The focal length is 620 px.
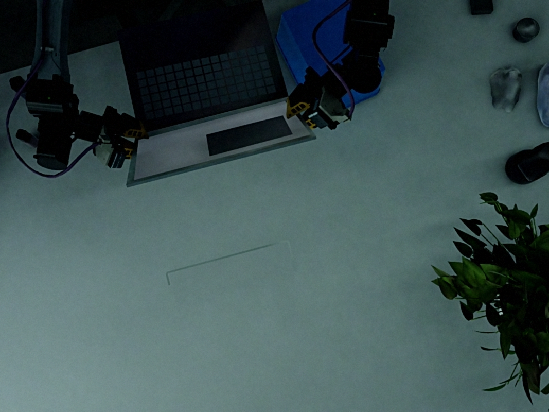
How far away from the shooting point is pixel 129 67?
1.370 metres

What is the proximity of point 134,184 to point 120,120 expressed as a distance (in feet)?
0.682

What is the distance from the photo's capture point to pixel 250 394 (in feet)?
4.688

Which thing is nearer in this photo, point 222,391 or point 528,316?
point 528,316

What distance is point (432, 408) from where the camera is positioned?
4.702ft

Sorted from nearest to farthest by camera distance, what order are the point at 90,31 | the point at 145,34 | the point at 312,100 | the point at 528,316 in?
the point at 312,100 → the point at 528,316 → the point at 145,34 → the point at 90,31

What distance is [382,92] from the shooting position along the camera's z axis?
5.056 feet

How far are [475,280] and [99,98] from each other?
0.973 m

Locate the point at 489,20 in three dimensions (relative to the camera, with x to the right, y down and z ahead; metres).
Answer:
(0.543, -0.468, 1.575)

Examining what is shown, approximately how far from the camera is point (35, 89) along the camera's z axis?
3.662 ft

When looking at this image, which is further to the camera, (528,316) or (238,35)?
(238,35)

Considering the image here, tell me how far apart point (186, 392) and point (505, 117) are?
1015 mm

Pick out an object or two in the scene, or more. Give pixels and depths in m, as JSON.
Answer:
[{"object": "small black dish", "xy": [526, 29], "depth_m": 1.550}, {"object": "green plant", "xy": [532, 312], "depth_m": 1.294}, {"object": "laptop computer", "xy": [200, 75], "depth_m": 1.365}, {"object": "small black desk fan", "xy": [516, 170], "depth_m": 1.468}]

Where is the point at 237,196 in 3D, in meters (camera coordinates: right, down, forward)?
(-0.090, -0.023, 1.495)

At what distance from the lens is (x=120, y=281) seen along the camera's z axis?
146.0cm

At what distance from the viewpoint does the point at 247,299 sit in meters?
1.460

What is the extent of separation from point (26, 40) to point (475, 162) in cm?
171.5

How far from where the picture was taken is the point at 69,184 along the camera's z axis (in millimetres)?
1491
